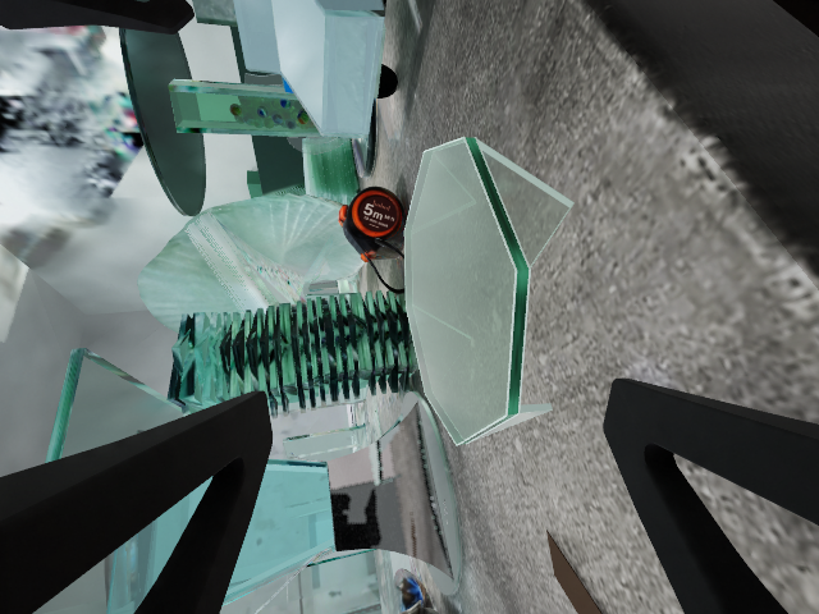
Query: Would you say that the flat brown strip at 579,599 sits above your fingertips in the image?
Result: No.
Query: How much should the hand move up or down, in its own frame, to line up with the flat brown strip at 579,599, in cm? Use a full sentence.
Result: The up/down offset of the flat brown strip at 579,599 from the tool axis, in the end effector's frame, is 12.9cm down.
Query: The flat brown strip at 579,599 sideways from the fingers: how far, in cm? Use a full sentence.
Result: The lateral offset of the flat brown strip at 579,599 from the gripper fingertips is 6.9cm to the right.
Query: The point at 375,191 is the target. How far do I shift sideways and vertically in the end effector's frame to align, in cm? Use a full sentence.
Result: The sideways and vertical offset from the gripper's axis to the point at 375,191 is 4.1cm to the left and 2.5cm up.
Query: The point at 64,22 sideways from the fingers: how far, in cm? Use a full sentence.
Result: The lateral offset of the point at 64,22 from the gripper fingertips is 14.5cm to the left.
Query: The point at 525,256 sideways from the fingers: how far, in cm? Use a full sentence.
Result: The lateral offset of the point at 525,256 from the gripper fingertips is 3.2cm to the right.
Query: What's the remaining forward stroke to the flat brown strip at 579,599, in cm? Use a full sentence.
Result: The axial distance from the jaws to the flat brown strip at 579,599 is 3.8cm.
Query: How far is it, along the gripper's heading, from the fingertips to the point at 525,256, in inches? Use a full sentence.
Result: The forward offset of the point at 525,256 from the gripper's fingertips along the tool axis is 2.0in.
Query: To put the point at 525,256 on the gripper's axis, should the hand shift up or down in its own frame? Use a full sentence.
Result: In the tool frame, the vertical direction toward the point at 525,256 is up.
